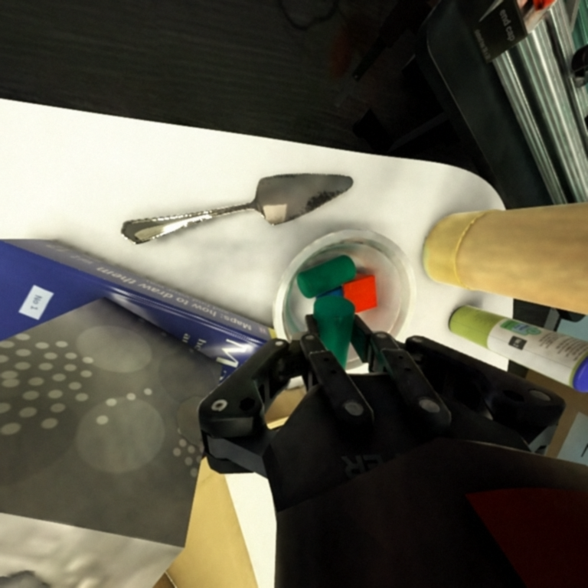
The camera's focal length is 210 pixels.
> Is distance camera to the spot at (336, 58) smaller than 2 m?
Yes
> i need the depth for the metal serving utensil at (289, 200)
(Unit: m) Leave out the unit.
0.219
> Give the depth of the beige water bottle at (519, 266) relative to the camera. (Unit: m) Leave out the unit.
0.182
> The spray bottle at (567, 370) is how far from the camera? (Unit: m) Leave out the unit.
0.205
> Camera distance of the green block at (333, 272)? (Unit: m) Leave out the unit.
0.216
